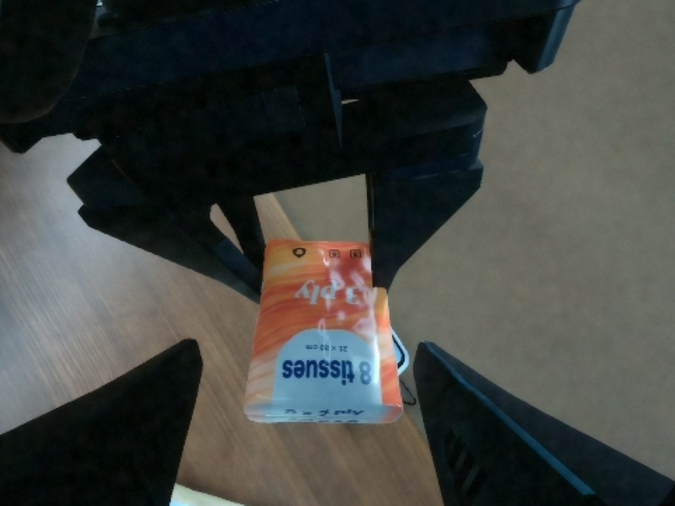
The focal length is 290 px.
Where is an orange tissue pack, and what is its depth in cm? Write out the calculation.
Pixel: (326, 316)
Endpoints: (323, 421), (326, 241)
Span in pixels = sqrt((326 - 323)^2 + (421 - 241)^2) = 180 px
Real span ≈ 7.1 cm
Distance = focal length * real span / span in pixels = 290 * 7.1 / 180 = 11.4 cm
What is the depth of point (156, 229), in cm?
6.9
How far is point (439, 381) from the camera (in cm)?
8.6
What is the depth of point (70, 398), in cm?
23.9
